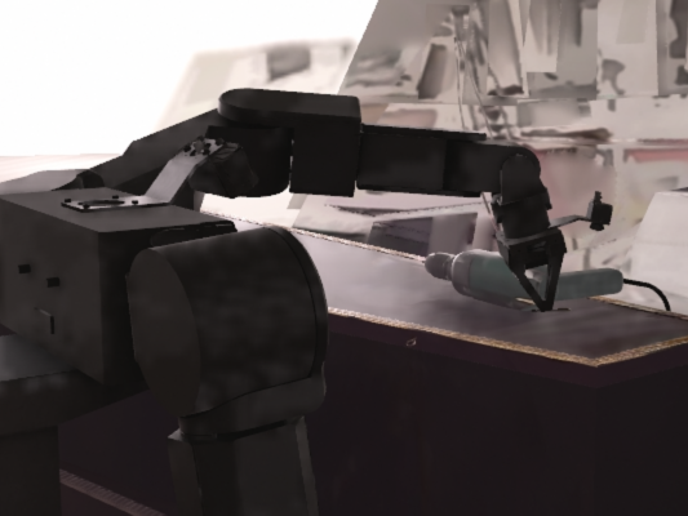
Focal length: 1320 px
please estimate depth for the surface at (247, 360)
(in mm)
Approximately 899 mm.
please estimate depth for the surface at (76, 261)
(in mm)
Approximately 1014 mm.
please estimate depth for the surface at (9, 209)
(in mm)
Approximately 1142 mm.
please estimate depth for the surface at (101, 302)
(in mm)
Approximately 979 mm.
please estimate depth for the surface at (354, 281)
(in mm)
Approximately 1976 mm.
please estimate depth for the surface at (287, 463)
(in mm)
Approximately 931 mm.
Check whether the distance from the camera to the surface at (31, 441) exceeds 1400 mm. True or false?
false
